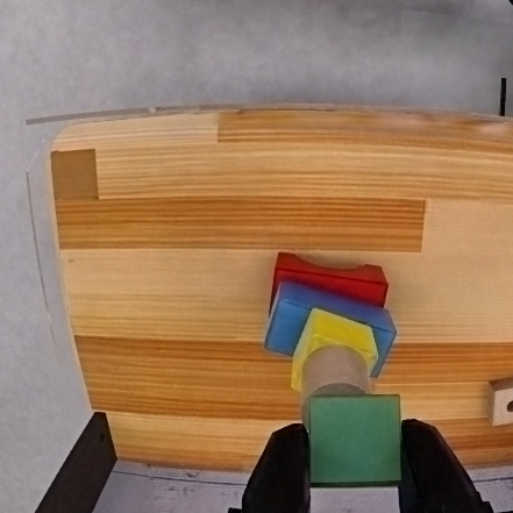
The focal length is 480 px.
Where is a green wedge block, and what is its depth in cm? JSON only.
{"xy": [340, 422], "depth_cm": 14.7}
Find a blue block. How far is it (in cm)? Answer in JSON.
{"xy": [282, 315], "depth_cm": 22.7}
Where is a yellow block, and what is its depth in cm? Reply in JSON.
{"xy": [313, 337], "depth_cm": 19.8}
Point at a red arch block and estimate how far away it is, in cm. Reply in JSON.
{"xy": [376, 287], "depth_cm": 25.2}
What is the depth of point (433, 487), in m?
0.120
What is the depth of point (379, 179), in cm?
26.1
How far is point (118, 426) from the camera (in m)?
0.324
